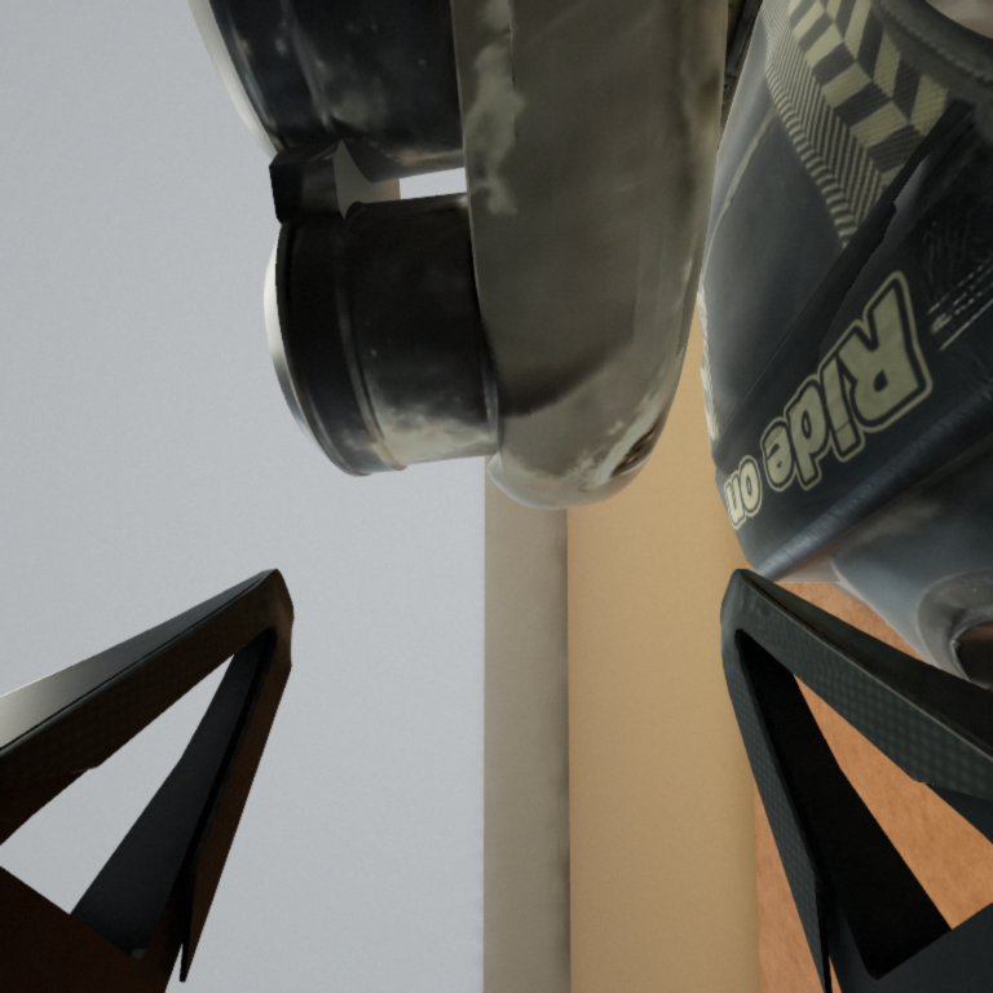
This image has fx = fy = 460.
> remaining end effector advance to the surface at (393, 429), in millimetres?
73mm
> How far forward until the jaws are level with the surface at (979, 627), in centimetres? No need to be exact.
7cm
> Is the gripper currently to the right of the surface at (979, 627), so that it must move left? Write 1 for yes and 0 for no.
0
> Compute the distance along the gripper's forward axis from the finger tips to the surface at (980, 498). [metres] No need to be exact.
0.07m
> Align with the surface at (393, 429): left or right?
left
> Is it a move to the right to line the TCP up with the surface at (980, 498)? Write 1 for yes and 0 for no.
1
